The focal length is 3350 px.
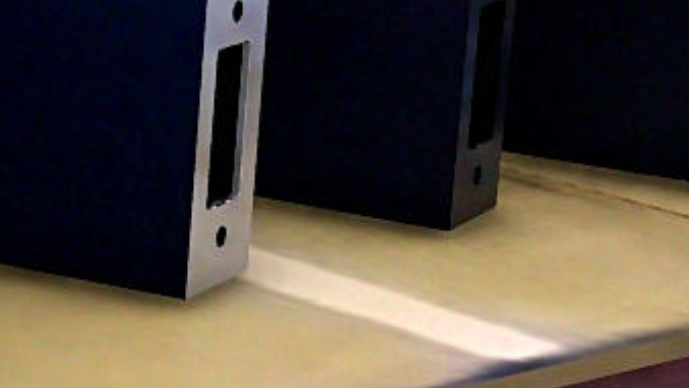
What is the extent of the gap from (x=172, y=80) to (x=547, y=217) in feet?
0.513

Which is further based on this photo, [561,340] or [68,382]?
[561,340]

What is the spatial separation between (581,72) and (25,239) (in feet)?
0.684

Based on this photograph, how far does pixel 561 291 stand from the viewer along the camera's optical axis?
0.802 m

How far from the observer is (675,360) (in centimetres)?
78.4

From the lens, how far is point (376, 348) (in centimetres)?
74.1

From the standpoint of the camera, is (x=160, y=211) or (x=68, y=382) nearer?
(x=68, y=382)

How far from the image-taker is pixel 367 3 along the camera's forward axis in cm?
84.3

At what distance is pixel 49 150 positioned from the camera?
0.768 metres

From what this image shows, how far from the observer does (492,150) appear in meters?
0.866

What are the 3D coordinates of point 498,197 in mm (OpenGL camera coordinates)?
(41, -1, -893)

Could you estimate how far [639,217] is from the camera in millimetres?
884

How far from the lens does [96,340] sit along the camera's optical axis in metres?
0.729

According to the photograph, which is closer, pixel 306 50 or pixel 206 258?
pixel 206 258

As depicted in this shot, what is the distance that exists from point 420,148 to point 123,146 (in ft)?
0.357

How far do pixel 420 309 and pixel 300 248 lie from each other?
5.6cm

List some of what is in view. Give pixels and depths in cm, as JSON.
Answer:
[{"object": "dark blue box", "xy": [139, 88], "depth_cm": 75.6}]

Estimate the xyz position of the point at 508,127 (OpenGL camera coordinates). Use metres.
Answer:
(0.046, 0.019, -0.936)
